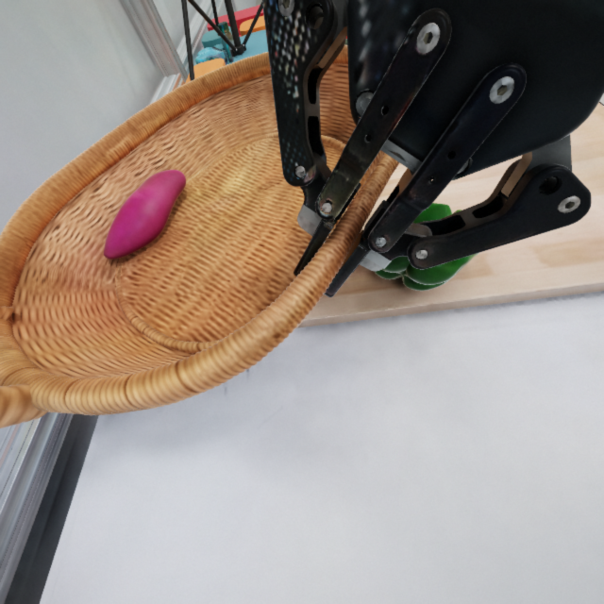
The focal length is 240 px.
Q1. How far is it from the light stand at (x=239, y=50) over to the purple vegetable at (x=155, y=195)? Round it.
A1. 87 cm

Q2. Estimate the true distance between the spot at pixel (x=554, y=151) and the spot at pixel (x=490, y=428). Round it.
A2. 18 cm

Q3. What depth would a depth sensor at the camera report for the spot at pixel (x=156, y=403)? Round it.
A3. 10 cm

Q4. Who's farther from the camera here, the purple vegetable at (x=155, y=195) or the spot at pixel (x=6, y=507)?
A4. the spot at pixel (x=6, y=507)

